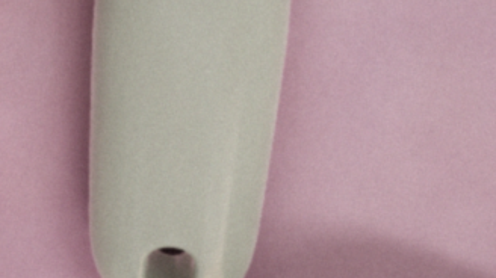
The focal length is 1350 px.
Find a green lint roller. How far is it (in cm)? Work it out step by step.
Pixel: (209, 166)
Edges: (92, 69), (281, 81)
Size in pixels = √((281 - 92)² + (81 - 69)²) = 189 px
Physical size ≈ 2.9 cm
Distance = focal length · physical size / size in pixels = 1350 · 2.9 / 189 = 20.7 cm
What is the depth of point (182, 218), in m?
0.216
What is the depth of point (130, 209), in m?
0.216
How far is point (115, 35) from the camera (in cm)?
19.9
